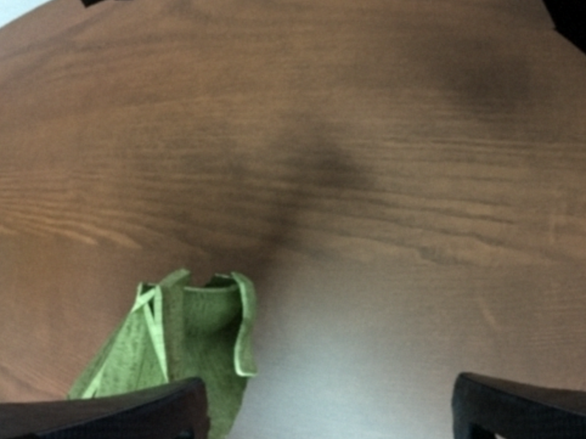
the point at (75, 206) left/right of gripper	left
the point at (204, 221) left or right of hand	left
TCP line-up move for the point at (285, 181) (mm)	left: 27, up: 43
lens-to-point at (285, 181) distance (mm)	307
